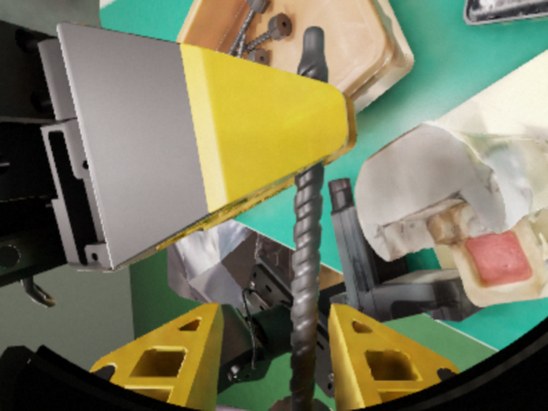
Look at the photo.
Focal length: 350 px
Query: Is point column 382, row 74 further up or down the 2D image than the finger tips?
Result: Up.
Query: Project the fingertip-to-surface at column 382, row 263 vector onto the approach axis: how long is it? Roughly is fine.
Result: 6 inches.
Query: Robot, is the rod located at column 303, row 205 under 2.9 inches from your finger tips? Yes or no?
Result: Yes.
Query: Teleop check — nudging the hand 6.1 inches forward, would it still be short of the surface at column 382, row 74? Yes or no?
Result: Yes.
